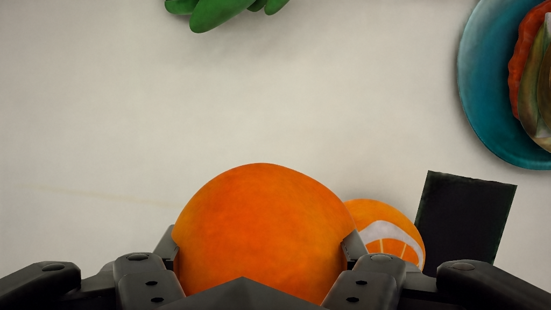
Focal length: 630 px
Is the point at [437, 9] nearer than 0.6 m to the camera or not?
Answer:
yes
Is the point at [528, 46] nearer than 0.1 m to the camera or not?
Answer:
no
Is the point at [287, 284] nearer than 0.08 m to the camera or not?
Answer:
no
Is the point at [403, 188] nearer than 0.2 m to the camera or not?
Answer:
no
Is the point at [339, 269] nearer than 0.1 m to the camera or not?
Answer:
no
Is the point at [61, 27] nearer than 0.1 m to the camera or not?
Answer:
no
